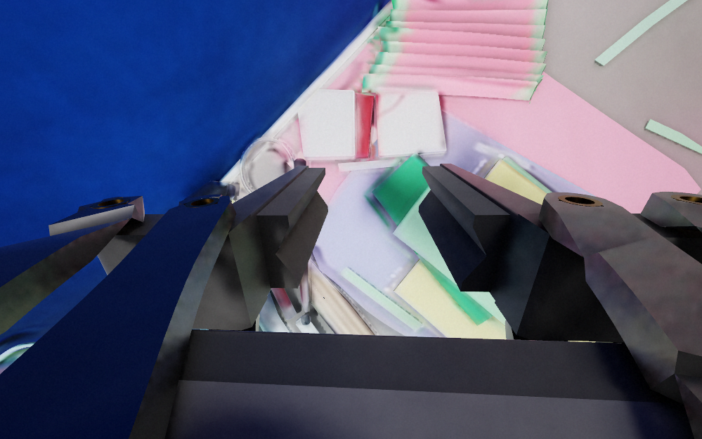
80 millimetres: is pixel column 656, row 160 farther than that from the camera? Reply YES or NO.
YES
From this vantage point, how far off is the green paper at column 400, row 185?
208 millimetres
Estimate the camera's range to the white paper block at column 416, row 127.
213 millimetres
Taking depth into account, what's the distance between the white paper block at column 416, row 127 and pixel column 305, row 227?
171 millimetres
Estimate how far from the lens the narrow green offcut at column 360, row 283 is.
212 millimetres
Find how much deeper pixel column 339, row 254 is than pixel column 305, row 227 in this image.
135 millimetres
